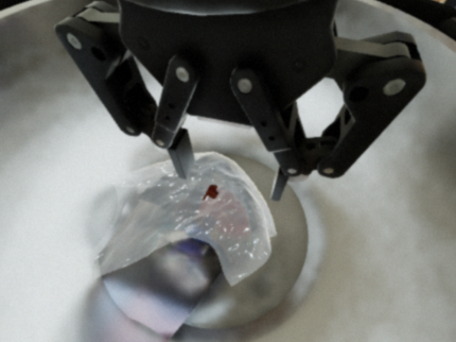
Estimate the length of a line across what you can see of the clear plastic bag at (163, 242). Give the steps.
True size ≈ 15.3 cm
Edge pixels: (106, 288), (247, 176)
Size in the image = √((247 - 106)² + (288 - 176)²) = 180 px
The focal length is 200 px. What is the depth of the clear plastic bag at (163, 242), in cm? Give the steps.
Distance from the camera = focal length · true size / size in the image = 200 · 15.3 / 180 = 17.0 cm
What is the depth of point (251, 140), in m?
0.243
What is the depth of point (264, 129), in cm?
9.0
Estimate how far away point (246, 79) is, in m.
0.073
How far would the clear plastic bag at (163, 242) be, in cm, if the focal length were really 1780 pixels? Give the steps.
Distance from the camera = focal length · true size / size in the image = 1780 · 15.3 / 180 = 151.3 cm
